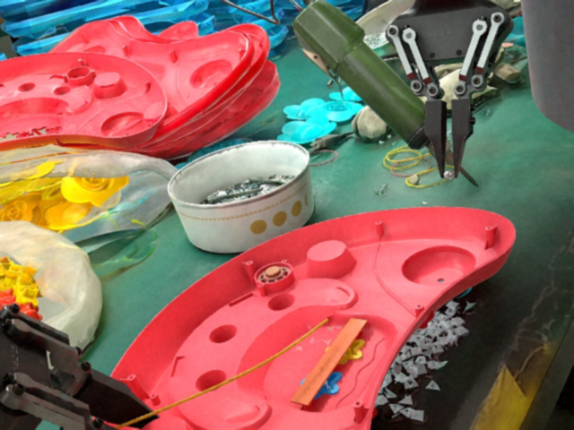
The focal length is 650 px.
measured distance the red tray @ <50, 93> to the point at <359, 331>: 0.55 m.
the point at <330, 222> camera depth: 0.55 m.
depth diff the red tray @ <50, 93> - the green electric screwdriver @ <315, 24>: 0.16 m.
camera distance difference the point at <335, 4> vs the point at <223, 366>: 0.87 m.
closer: the point at <125, 288> or the point at <359, 331>: The point at <359, 331>.
the point at <128, 249> camera depth: 0.66 m.
the point at <128, 249> → the green electric screwdriver @ <315, 24> length: 0.29 m.
viewer distance to the point at <545, 237>: 0.52 m.
